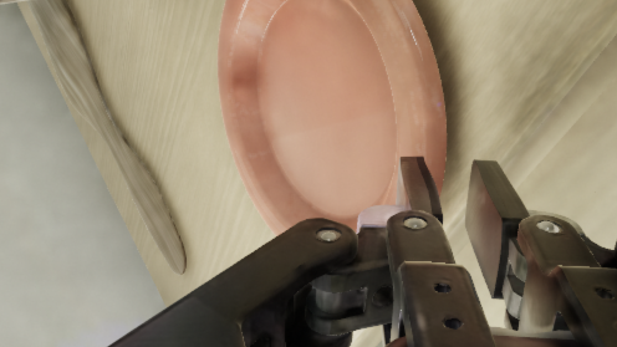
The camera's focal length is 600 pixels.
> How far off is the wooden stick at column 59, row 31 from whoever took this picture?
Looks like 48.9 centimeters.
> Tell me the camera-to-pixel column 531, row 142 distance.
The camera is 17.1 centimeters from pixel column 531, row 142.
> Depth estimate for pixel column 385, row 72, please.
Its depth is about 20.1 centimeters.
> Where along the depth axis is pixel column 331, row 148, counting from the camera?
23.6 centimeters or so.
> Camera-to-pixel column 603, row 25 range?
It's about 14.0 centimeters away.
